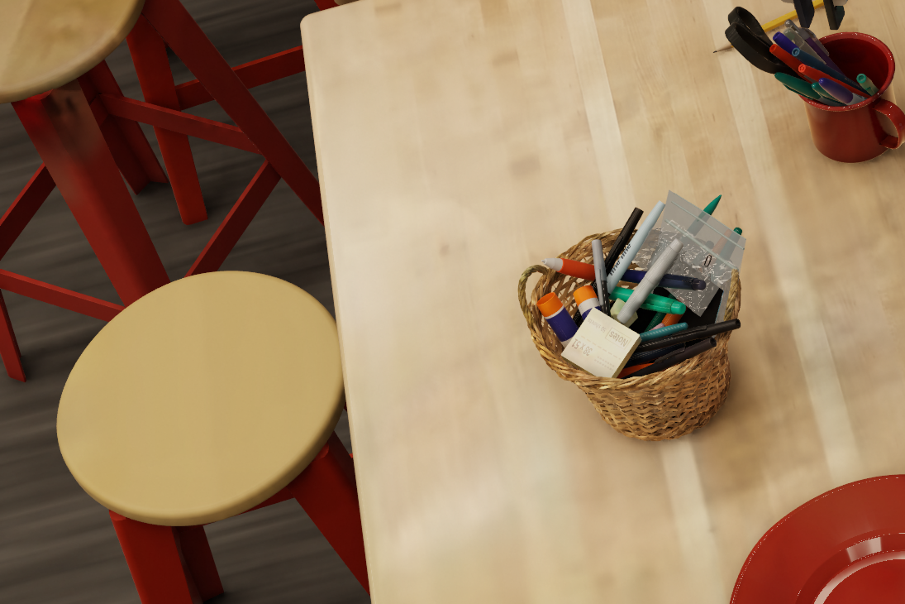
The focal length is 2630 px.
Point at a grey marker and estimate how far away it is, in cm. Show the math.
Pixel: (639, 299)
Edge pixels: (619, 321), (680, 241)
Apparent size = sqrt((680 - 619)^2 + (321 - 241)^2) = 101 px
Real size: about 8.3 cm
Distance = focal length * real size / apparent size = 2630 * 8.3 / 101 = 216.1 cm
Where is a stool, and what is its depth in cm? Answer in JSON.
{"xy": [260, 355], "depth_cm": 277.7}
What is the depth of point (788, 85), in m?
2.256
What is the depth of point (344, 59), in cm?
256.1
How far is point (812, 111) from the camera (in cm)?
229.9
